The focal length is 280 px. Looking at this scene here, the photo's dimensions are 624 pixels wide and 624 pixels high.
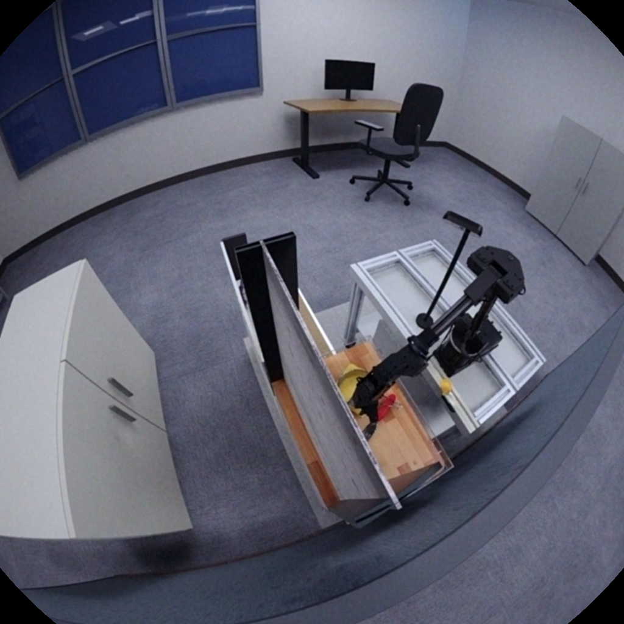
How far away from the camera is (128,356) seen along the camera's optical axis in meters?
0.965

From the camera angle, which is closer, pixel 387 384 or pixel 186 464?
pixel 387 384

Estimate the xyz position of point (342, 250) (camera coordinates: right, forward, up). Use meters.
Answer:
(0.211, 1.864, 0.423)

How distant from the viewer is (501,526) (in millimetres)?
264

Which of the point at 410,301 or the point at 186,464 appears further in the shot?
the point at 186,464

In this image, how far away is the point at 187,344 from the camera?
54.78 inches

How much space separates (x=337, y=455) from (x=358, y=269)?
0.704m

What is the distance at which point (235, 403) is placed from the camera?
1204mm

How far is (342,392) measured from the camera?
2.164 ft

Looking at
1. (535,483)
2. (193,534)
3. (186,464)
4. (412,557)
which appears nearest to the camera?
(412,557)

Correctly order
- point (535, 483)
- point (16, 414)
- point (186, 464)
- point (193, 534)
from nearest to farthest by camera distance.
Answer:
point (535, 483) < point (16, 414) < point (193, 534) < point (186, 464)

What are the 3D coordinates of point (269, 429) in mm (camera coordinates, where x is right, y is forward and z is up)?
(-188, 1132, -515)

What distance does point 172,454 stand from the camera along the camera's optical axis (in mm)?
1031

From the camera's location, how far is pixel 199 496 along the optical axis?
924mm

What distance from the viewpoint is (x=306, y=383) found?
37.1 centimetres

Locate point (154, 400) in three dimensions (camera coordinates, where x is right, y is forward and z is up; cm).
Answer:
(-70.8, 106.9, -39.9)

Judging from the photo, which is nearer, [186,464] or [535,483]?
[535,483]

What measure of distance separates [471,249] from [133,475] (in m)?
2.458

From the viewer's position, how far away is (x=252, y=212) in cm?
217.2

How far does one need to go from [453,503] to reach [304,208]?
7.213ft

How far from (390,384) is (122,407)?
0.866m

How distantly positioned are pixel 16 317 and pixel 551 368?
2690 millimetres

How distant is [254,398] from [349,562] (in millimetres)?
919
